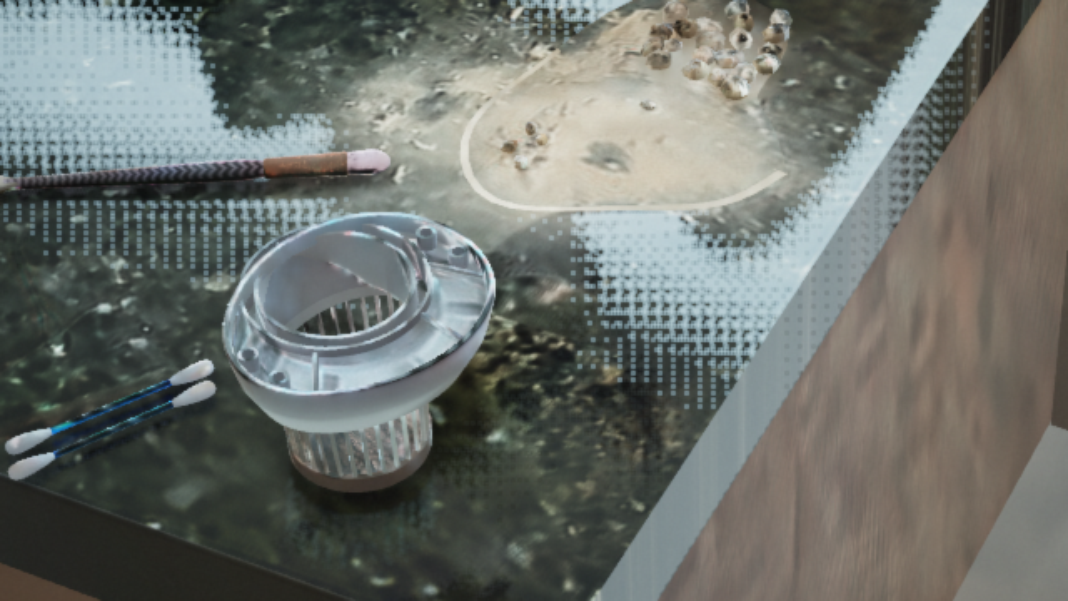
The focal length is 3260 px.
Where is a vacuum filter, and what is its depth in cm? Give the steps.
Location: (337, 383)
Edge pixels: (290, 454), (407, 213)
Apparent size = sqrt((407 - 290)**2 + (454 - 213)**2) = 268 px
True size ~ 8.9 cm
Distance from the camera = focal length * true size / apparent size = 3260 * 8.9 / 268 = 108.3 cm
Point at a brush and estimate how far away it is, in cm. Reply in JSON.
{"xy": [182, 172], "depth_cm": 120.0}
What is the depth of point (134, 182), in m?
1.202
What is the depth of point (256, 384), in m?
1.023
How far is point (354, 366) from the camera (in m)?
1.035
